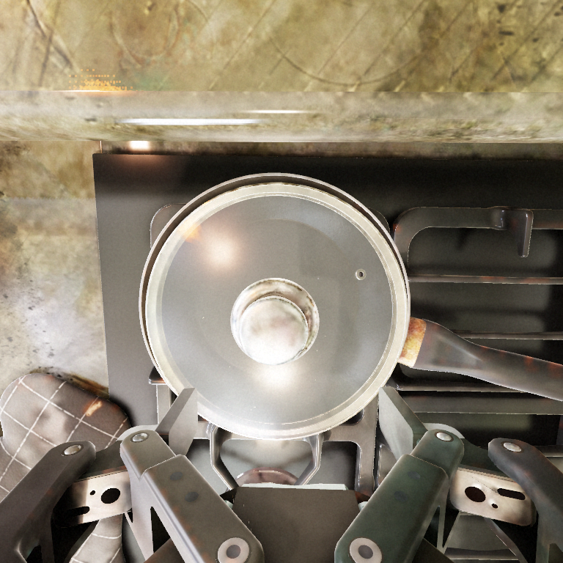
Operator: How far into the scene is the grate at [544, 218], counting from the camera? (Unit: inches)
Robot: 11.5 in
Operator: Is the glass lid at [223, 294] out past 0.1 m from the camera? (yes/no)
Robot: yes
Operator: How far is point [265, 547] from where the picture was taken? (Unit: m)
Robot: 0.070 m
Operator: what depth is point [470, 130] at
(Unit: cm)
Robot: 15.9 cm
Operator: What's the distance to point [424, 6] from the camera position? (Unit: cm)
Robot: 14.3 cm
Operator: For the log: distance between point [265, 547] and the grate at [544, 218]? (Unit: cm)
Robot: 35.3 cm
